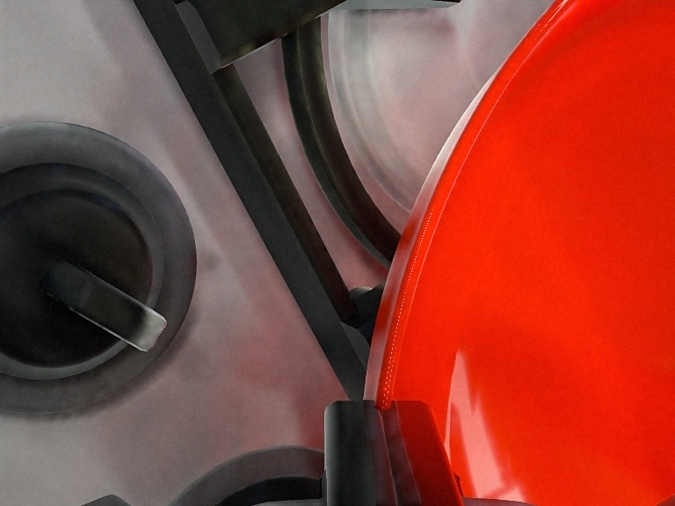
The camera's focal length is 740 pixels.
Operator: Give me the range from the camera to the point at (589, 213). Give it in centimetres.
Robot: That's 14.4 centimetres.
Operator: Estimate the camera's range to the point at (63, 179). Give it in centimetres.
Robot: About 11.6 centimetres from the camera.
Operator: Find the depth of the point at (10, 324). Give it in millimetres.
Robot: Roughly 111 millimetres.
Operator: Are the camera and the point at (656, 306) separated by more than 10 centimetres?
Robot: yes
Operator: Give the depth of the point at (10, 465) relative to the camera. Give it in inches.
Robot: Roughly 5.0 inches.
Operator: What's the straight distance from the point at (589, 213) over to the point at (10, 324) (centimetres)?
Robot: I'd say 10.5 centimetres.
